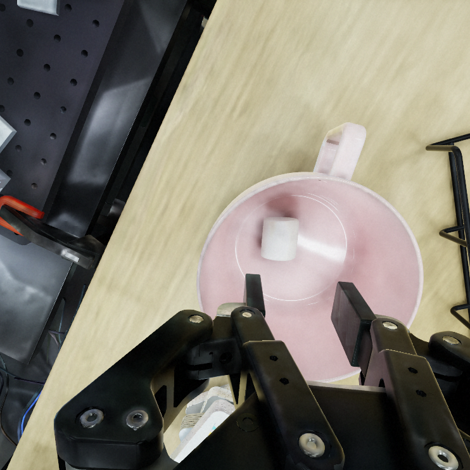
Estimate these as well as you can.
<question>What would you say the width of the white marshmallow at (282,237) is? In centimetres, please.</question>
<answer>2.6 centimetres</answer>
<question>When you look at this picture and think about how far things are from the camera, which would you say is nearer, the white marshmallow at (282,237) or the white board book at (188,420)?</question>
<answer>the white marshmallow</answer>
